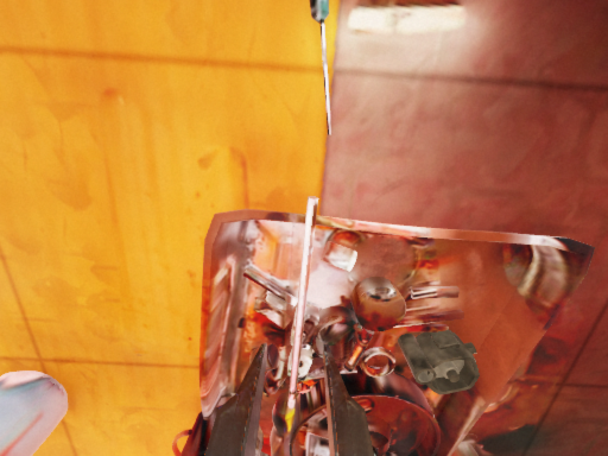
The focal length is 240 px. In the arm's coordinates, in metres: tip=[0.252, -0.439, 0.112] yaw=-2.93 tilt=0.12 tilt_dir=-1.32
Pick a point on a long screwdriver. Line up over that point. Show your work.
Long screwdriver: at (280, 429)
Where the gripper would land: (299, 259)
Gap right in the image ≈ -0.018 m
Gap up in the image ≈ -0.166 m
Image right, in the arm's axes = (cos(yaw), sin(yaw)) = (cos(-2.93), sin(-2.93)) = (-0.978, -0.210)
Image up, in the arm's axes = (-sin(yaw), cos(yaw)) = (0.210, -0.978)
Move = gap right × image right + gap up × image up = -0.018 × (-0.978, -0.210) + (-0.166) × (0.210, -0.978) = (-0.017, 0.166) m
Target = tip + move = (0.252, -0.439) + (-0.017, 0.166) = (0.235, -0.273) m
Distance to move = √((-0.017)² + 0.166²) = 0.167 m
Already lined up (within 0.02 m)? 0.167 ≥ 0.02, so no
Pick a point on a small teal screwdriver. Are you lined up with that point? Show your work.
Small teal screwdriver: at (320, 12)
Where the gripper would land: (299, 259)
Gap right in the image ≈ 0.013 m
Gap up in the image ≈ 0.175 m
Image right, in the arm's axes = (cos(yaw), sin(yaw)) = (cos(-2.93), sin(-2.93)) = (-0.978, -0.210)
Image up, in the arm's axes = (-sin(yaw), cos(yaw)) = (0.210, -0.978)
Move = gap right × image right + gap up × image up = 0.013 × (-0.978, -0.210) + 0.175 × (0.210, -0.978) = (0.024, -0.174) m
Target = tip + move = (0.252, -0.439) + (0.024, -0.174) = (0.276, -0.613) m
Distance to move = √(0.024² + (-0.174)²) = 0.176 m
Lined up (within 0.02 m)? 0.176 ≥ 0.02, so no
